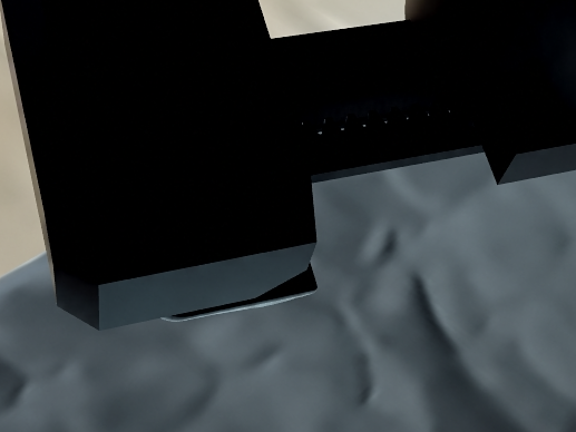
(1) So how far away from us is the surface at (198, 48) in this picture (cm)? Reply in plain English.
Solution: Close to 18.2 centimeters.
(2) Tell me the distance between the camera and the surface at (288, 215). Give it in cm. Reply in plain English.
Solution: Roughly 17.7 centimeters.
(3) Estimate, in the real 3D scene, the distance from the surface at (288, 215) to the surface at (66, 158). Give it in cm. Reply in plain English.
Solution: roughly 3.3 centimeters
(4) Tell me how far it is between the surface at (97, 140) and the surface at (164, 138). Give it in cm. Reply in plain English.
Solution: Approximately 1.0 centimeters.
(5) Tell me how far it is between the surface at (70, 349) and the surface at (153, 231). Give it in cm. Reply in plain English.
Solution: Just about 25.2 centimeters.
